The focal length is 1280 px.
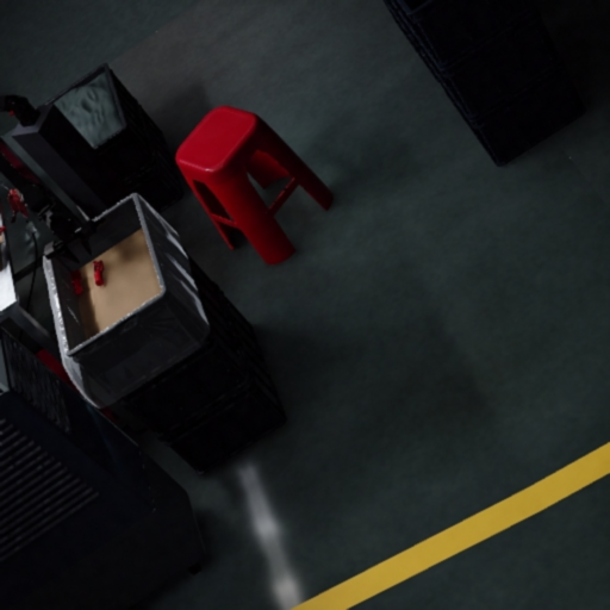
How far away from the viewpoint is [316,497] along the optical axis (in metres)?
4.01

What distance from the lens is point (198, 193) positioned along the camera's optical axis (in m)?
4.72

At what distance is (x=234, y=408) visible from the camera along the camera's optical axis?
4.16 m

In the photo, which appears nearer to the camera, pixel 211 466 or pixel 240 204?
pixel 211 466

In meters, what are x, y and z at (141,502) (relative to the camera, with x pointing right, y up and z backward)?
(-0.478, -0.575, -3.719)

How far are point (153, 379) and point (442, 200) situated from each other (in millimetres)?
1274

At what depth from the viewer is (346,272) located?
4.57 metres

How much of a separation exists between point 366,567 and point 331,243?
4.500 feet

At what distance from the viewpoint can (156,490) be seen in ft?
12.71

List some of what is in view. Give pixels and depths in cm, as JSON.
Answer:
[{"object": "lined bin", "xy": [112, 373], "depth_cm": 388.5}, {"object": "red plastic stool", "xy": [228, 131], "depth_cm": 459.9}, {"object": "stacked crate", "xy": [205, 381], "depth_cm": 404.8}]

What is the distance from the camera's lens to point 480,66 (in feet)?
13.78

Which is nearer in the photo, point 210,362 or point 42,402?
point 42,402

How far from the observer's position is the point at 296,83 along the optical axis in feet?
17.78

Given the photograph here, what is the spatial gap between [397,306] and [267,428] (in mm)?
603

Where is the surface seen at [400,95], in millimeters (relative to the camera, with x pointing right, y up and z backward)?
(377, 823, -5017)

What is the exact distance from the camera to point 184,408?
4.09 m

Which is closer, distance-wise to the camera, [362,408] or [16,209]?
[362,408]

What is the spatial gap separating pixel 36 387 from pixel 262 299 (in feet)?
4.55
